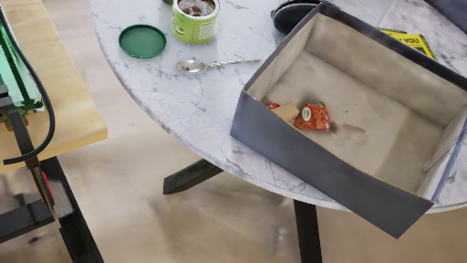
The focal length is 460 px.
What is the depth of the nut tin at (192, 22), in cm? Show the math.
True size: about 8.5 cm
Edge pixels: (171, 22), (216, 22)
Size in the image = 216 - 171 = 45 px
Distance from the camera = focal length * true size / size in the image = 460 * 8.5 / 45 = 86.9 cm
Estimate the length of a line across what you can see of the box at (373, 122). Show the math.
True size: about 32.3 cm
Edge pixels: (269, 57), (450, 170)
Size in the image = sqrt((450 - 269)^2 + (170 - 57)^2) = 213 px
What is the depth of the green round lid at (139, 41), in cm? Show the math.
True size: about 8.8 cm
Edge pixels: (118, 41), (166, 41)
Size in the image = 166 - 118 = 48 px
Distance from the camera = focal length * true size / size in the image = 460 * 8.8 / 48 = 84.3 cm
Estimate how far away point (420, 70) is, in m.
0.794
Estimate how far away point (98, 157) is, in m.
1.517
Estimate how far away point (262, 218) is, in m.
1.483
